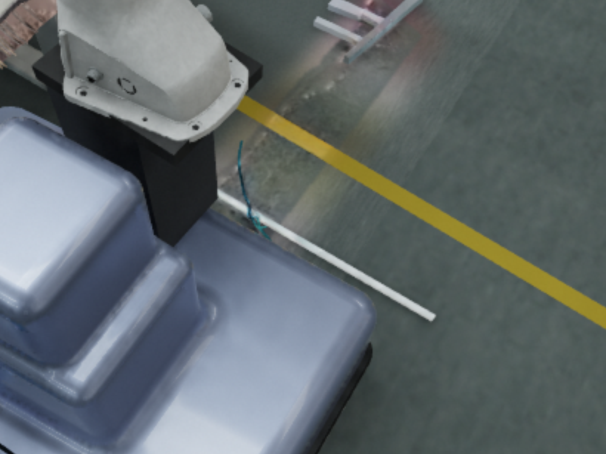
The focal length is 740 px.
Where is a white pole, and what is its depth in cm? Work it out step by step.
Position in the image: (423, 312)
Edge pixels: (251, 212), (432, 317)
Size in pixels = √((432 − 251)² + (317 − 212)²) = 209 px
Actual size ≈ 45.7 cm
Depth = focal length × actual size ÷ size in pixels = 740 × 45.7 ÷ 209 = 161.8 cm
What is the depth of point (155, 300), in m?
0.927
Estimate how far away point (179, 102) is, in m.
0.818
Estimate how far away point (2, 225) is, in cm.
76.1
